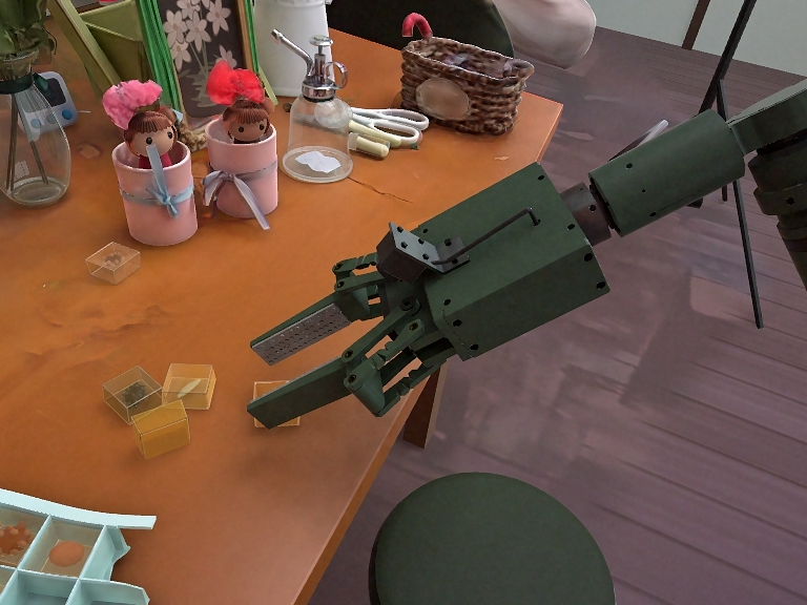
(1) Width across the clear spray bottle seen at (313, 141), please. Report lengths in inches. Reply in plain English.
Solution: A gripper closing on the clear spray bottle seen at (313, 141) needs an opening of about 2.5 inches.
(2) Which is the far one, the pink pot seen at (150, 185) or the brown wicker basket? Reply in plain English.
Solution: In terms of distance to the camera, between the pink pot seen at (150, 185) and the brown wicker basket the larger belongs to the brown wicker basket.
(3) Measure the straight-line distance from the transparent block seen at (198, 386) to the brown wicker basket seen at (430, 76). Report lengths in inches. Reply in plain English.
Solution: From the transparent block seen at (198, 386) to the brown wicker basket seen at (430, 76) it is 21.5 inches.
